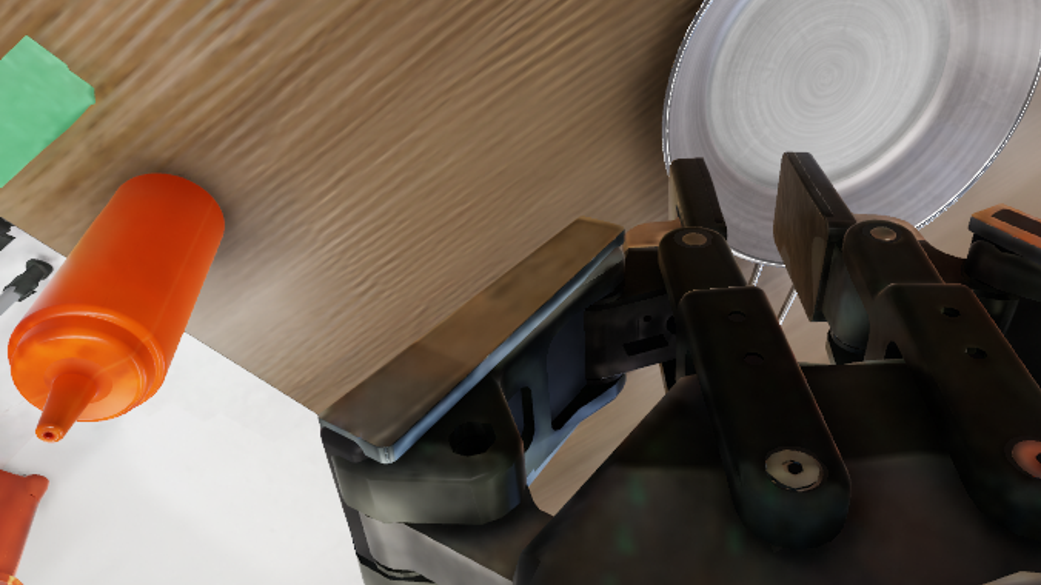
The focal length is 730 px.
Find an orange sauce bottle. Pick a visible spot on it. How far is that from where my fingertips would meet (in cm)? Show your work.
Where the fingertips would meet: pixel (740, 193), depth ≈ 16.8 cm
Orange sauce bottle: pixel (173, 230), depth ≈ 21.7 cm
Ahead = object depth − fingertip depth = 21.7 − 16.8 = 4.9 cm
Right of the fingertips ≈ -15.9 cm
Down from the fingertips ≈ 0.4 cm
Total distance = √(ahead² + right² + down²) = √(4.9² + (-15.9)² + 0.4²) = 16.6 cm
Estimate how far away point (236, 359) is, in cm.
29.4
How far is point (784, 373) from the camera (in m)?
0.088
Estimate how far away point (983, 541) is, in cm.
7.4
